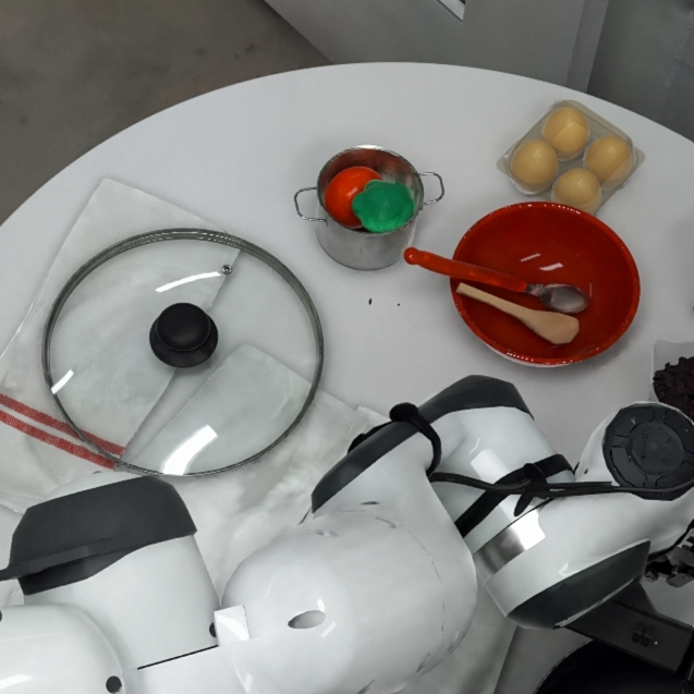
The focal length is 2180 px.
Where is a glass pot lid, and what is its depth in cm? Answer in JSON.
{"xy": [165, 368], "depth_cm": 187.2}
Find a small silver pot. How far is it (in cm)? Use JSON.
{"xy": [389, 247], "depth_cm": 192.4}
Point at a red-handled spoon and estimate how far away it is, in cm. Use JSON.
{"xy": [573, 299], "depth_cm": 192.5}
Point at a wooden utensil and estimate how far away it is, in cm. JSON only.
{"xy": [565, 329], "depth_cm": 190.5}
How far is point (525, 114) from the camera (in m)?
2.034
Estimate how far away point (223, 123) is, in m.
2.042
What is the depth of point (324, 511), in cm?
135.1
